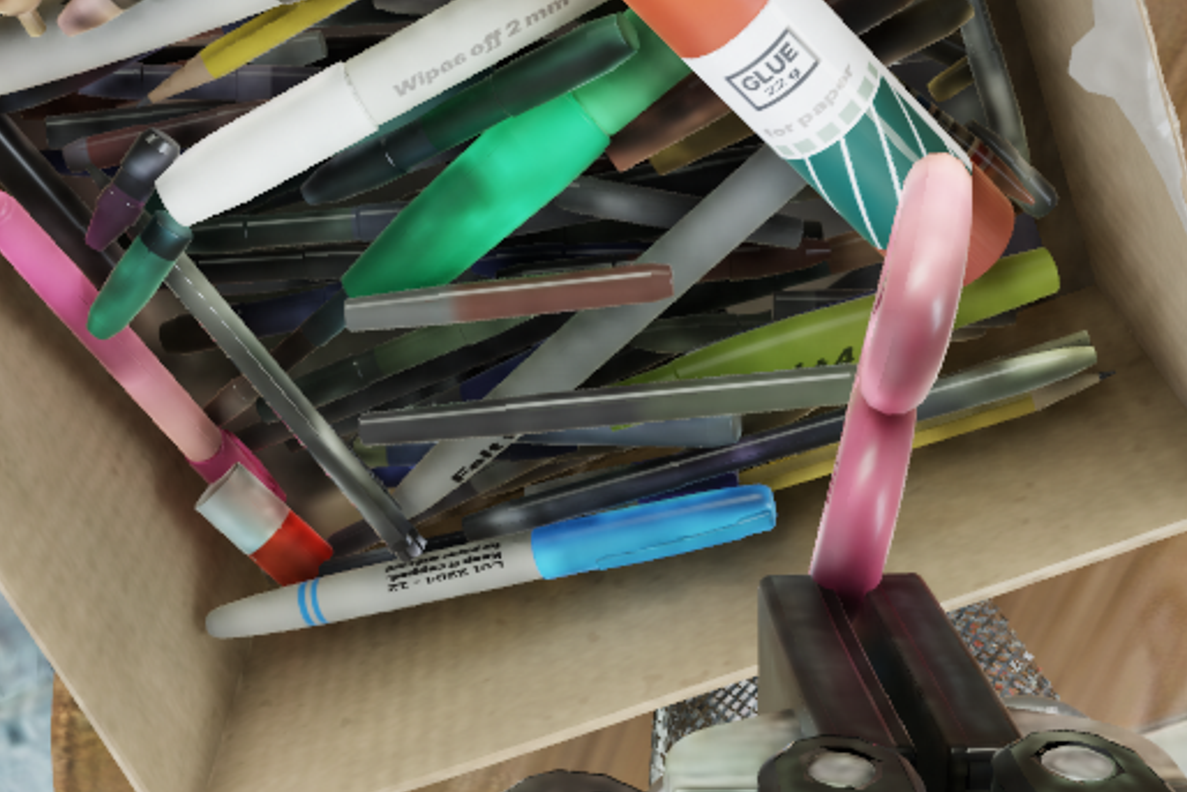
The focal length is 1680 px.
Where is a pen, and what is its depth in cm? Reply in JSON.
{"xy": [107, 1], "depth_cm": 31.2}
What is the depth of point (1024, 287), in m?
0.355
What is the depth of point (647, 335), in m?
0.391
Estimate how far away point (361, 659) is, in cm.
40.1
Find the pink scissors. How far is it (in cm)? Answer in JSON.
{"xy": [874, 419], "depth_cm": 16.2}
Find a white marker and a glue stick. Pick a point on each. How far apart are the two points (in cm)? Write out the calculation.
White marker: pixel (483, 31), depth ≈ 32.4 cm
Glue stick: pixel (850, 146), depth ≈ 32.2 cm
Difference in the image plane ≈ 7.4 cm
Depth difference = 32.4 - 32.2 = 0.2 cm
Total distance = √(difference in the image plane² + depth difference²) = √(7.4² + 0.2²) = 7.4 cm
